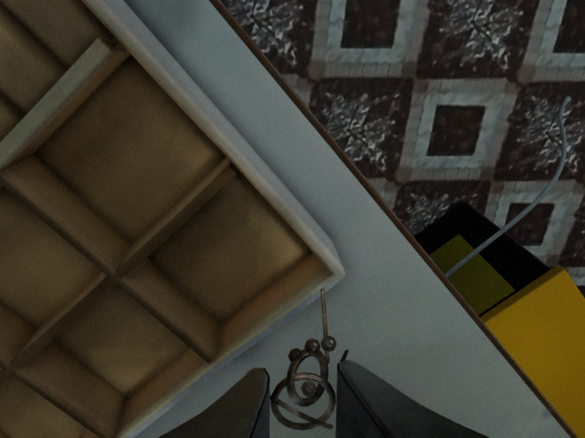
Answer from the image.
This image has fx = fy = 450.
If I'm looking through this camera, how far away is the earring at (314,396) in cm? 9.8
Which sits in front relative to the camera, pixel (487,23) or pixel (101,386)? pixel (101,386)
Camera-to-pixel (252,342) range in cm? 13.7
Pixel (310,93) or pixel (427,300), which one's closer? pixel (427,300)
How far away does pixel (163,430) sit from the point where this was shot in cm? 18.0
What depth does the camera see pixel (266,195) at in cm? 12.1
